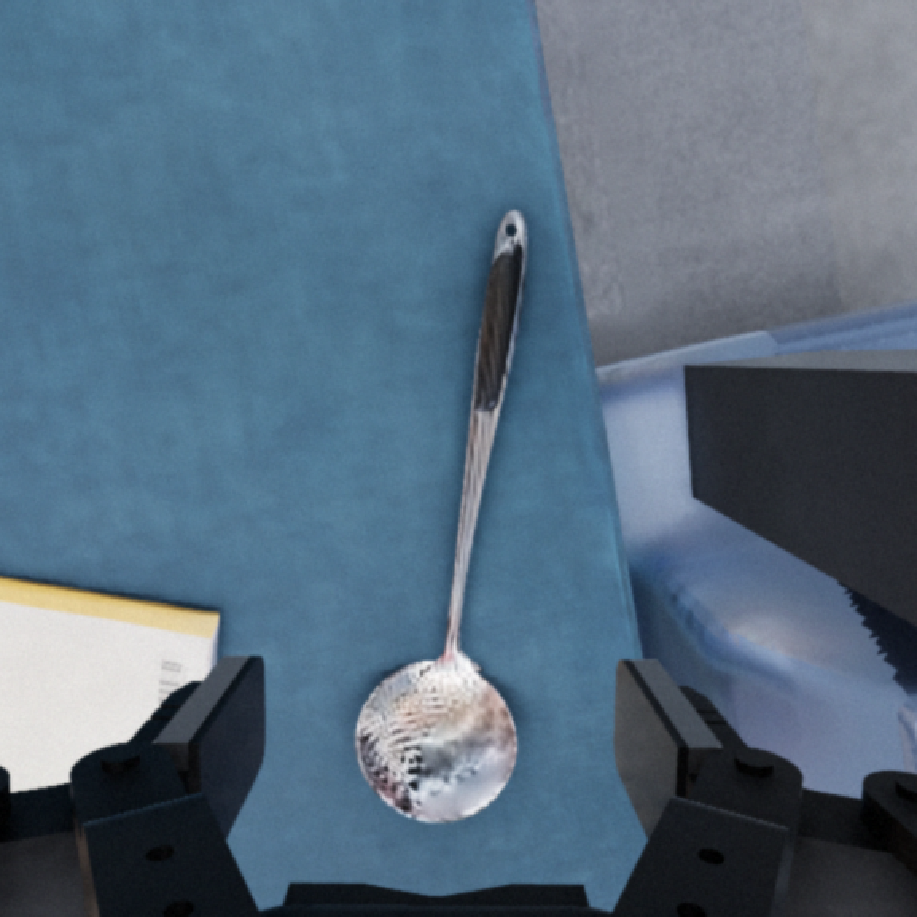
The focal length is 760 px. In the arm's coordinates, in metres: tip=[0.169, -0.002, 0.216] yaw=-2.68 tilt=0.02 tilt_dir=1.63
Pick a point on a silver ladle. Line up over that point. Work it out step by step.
Silver ladle: at (421, 753)
Going straight down, the gripper lands at: (447, 497)
Offset right in the picture ≈ -0.011 m
Offset up in the picture ≈ -0.121 m
Picture right, in the arm's axes = (cos(yaw), sin(yaw)) = (cos(-2.68), sin(-2.68)) = (-0.895, -0.445)
Picture up, in the arm's axes = (-sin(yaw), cos(yaw)) = (0.445, -0.895)
Move = offset right · picture right + offset up · picture up = -0.011 · (-0.895, -0.445) + (-0.121) · (0.445, -0.895) = (-0.044, 0.113) m
Goal = tip + move = (0.169, -0.002) + (-0.044, 0.113) = (0.125, 0.111) m
Distance to move = √((-0.044)² + 0.113²) = 0.121 m
Lined up already (within 0.02 m)? 0.121 ≥ 0.02, so no
